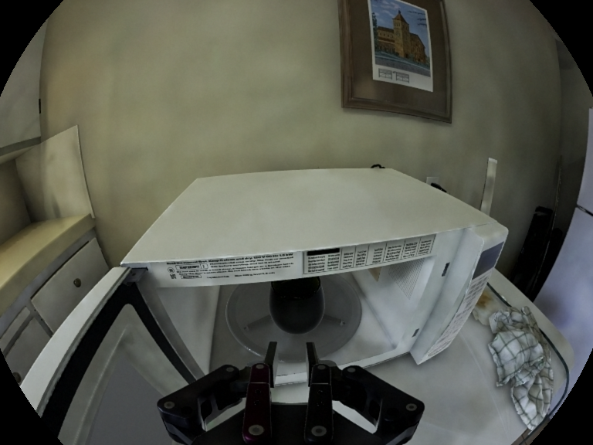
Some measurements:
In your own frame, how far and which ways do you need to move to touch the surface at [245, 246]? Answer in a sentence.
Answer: Along the gripper's own axes, the surface at [245, 246] is offset from the fingertips by 1.8 inches to the left, 3.4 inches up and 1.8 inches forward.
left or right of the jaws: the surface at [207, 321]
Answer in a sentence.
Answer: With the gripper as reference, the surface at [207, 321] sits to the left.
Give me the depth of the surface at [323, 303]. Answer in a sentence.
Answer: From the lens, the surface at [323, 303] is about 14.6 inches away.
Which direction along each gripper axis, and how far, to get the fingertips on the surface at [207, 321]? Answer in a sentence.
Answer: Go 6.5 inches to the left, 2.8 inches down and 8.3 inches forward.
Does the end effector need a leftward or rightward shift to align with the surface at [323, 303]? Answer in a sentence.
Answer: Relative to the end effector, the surface at [323, 303] falls on the right.
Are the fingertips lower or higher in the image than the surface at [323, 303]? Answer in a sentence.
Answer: The fingertips are lower in the image.
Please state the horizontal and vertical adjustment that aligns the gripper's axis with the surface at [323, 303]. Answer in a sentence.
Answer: It's 2.0 inches to the right and 1.0 inches down in the gripper's frame.
